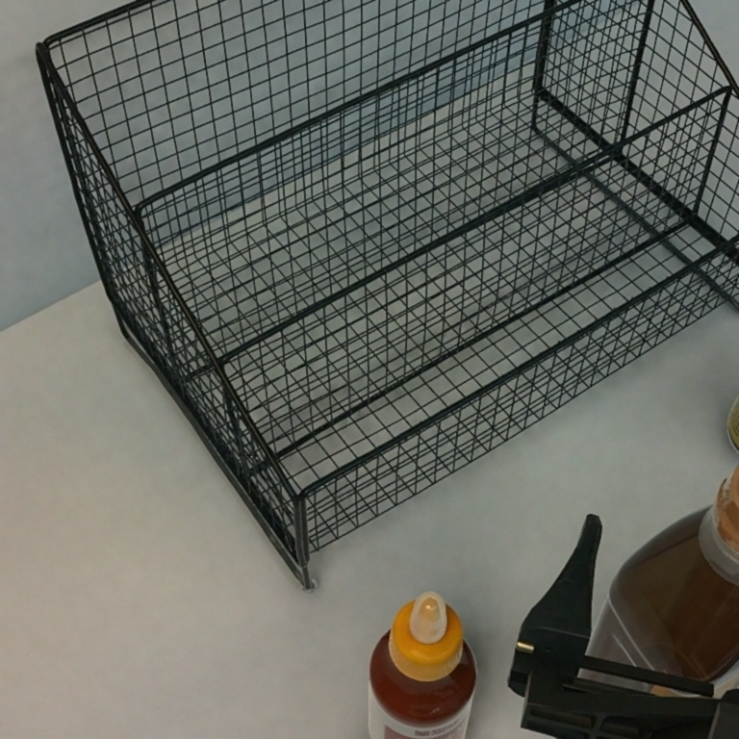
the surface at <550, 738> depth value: 60.8 cm
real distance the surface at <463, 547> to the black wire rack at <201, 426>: 16.8 cm
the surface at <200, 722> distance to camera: 61.3 cm
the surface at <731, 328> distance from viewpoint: 76.4 cm
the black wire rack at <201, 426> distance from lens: 66.6 cm
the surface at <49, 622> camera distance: 64.5 cm
